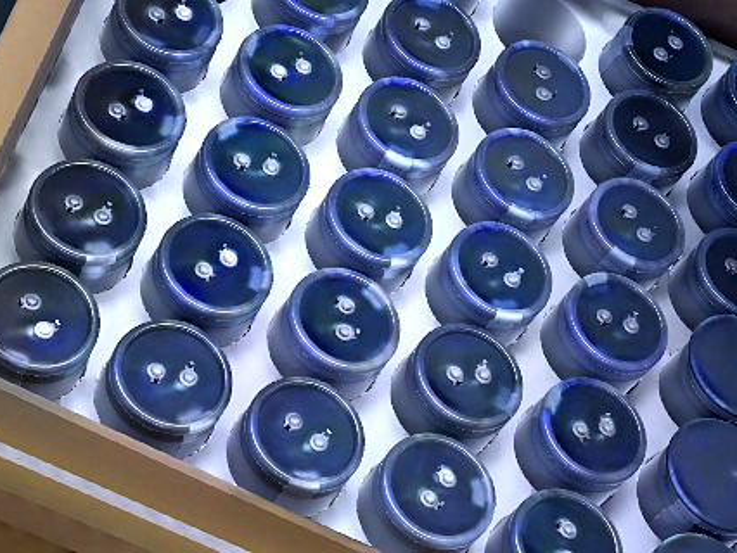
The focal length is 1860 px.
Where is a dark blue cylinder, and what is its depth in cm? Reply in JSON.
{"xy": [312, 432], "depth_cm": 56.6}
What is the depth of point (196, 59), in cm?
62.6
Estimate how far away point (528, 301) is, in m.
0.62
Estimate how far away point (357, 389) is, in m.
0.59
